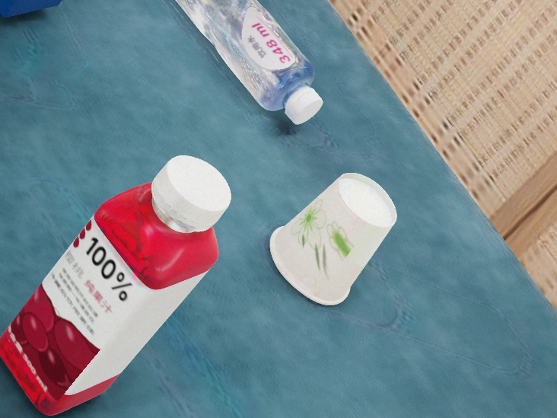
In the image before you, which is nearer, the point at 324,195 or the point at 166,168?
the point at 166,168

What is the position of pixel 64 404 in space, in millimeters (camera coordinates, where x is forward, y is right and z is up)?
(822, -129, -118)

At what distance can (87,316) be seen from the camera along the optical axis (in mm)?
780

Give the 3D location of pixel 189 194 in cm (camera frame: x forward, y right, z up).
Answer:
(73.5, -4.8, 0.8)

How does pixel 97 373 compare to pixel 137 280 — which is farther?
pixel 97 373

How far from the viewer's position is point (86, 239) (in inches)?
30.25

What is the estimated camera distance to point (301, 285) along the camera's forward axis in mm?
1045

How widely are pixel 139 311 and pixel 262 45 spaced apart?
439mm

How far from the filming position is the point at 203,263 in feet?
2.525

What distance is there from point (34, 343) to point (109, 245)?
0.096 metres

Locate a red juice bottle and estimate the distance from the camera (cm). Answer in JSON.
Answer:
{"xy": [65, 326], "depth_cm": 79.3}

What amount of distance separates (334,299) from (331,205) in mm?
83

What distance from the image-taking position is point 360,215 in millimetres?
1019

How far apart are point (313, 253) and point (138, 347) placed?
0.781 feet

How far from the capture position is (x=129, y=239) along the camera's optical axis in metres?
0.749

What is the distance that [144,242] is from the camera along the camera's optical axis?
746 mm

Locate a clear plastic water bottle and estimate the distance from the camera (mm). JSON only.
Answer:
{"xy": [282, 74], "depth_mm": 1147}

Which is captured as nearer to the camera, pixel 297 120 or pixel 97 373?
pixel 97 373

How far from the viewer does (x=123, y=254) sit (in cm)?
75.3
